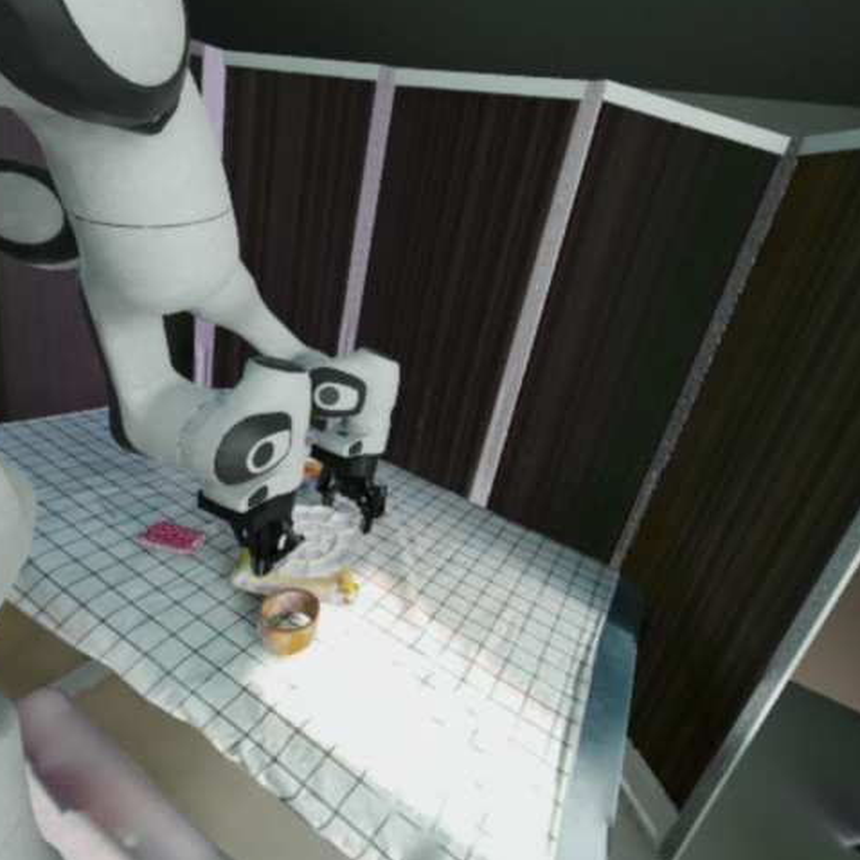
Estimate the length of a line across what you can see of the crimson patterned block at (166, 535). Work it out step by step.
Physical span ~ 9.6 cm
Endpoints: (145, 530), (197, 543)
Span in the image = sqrt((197 - 145)**2 + (543 - 530)**2) = 54 px
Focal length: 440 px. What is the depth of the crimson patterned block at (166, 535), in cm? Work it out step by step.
Depth = focal length * physical span / span in the image = 440 * 9.6 / 54 = 78.2 cm
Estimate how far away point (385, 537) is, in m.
0.95
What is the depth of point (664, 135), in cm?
97.8
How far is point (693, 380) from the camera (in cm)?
117.1
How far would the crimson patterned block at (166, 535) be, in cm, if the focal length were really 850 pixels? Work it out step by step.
Depth = focal length * physical span / span in the image = 850 * 9.6 / 54 = 151.1 cm
